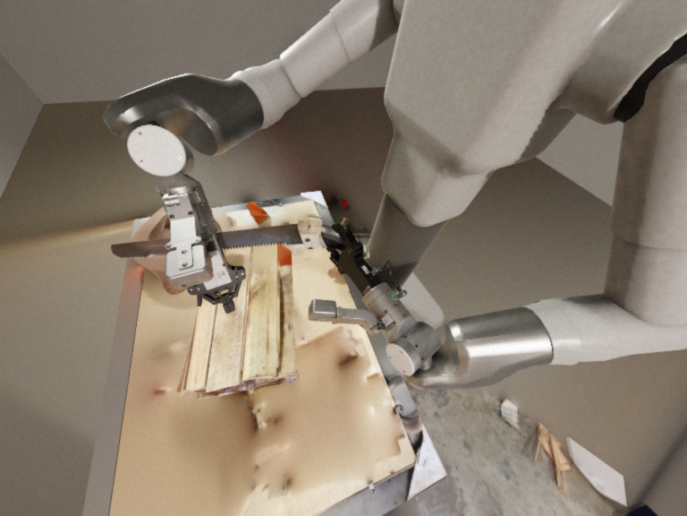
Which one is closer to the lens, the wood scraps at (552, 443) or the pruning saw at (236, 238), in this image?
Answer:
The pruning saw.
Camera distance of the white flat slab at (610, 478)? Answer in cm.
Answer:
Approximately 93 centimeters.
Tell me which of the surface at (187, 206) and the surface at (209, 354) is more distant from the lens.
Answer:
The surface at (209, 354).
